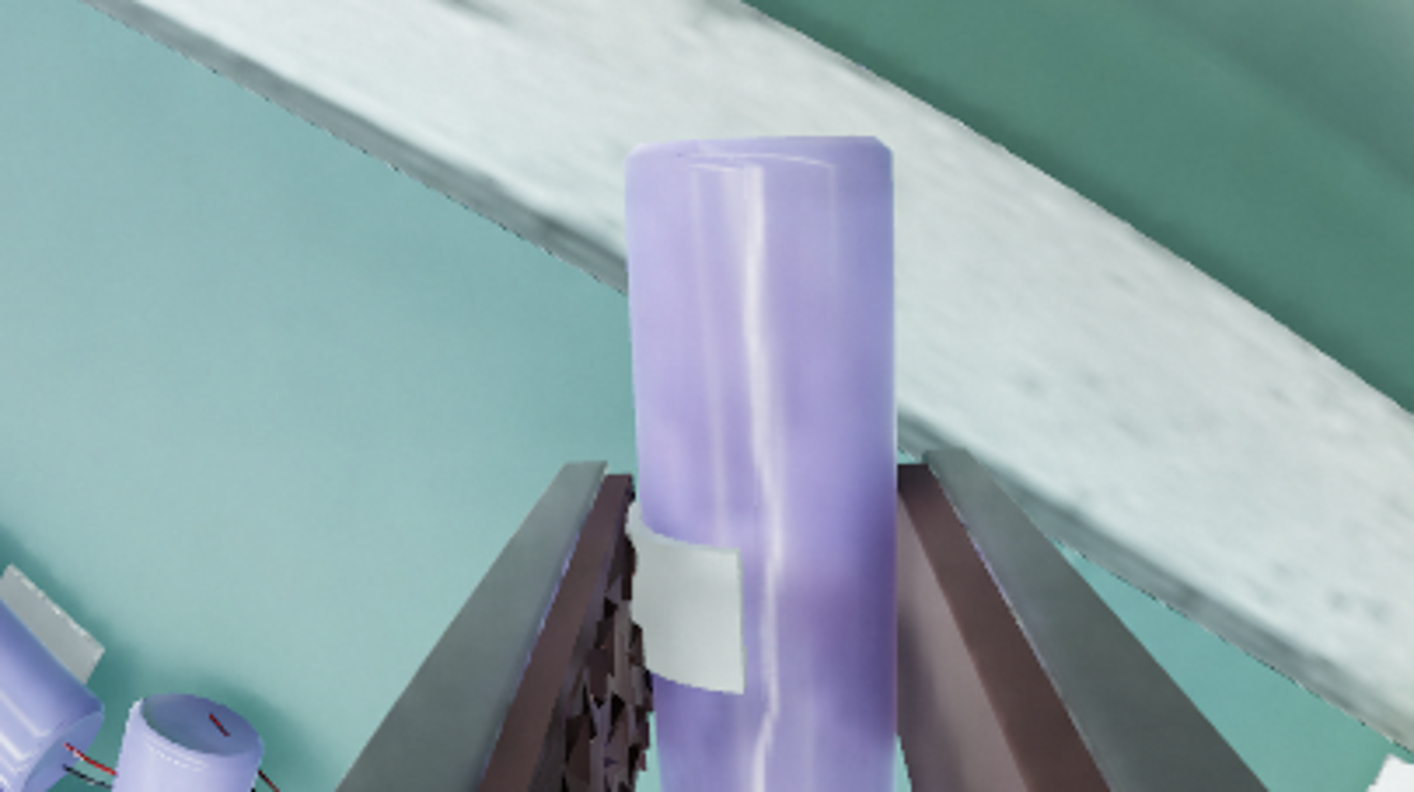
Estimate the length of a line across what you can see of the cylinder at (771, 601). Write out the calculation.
Real size ≈ 1.8 cm
Edge pixels: (632, 615), (896, 590)
Size in the image = √((896 − 632)² + (615 − 590)²) = 265 px
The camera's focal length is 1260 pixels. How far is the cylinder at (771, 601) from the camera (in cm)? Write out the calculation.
Depth = focal length × real size ÷ size in the image = 1260 × 1.8 ÷ 265 = 8.6 cm
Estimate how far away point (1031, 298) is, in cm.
14.7
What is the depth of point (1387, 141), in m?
0.173
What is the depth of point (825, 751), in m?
0.085
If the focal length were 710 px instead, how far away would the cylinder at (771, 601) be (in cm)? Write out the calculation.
Depth = focal length × real size ÷ size in the image = 710 × 1.8 ÷ 265 = 4.8 cm
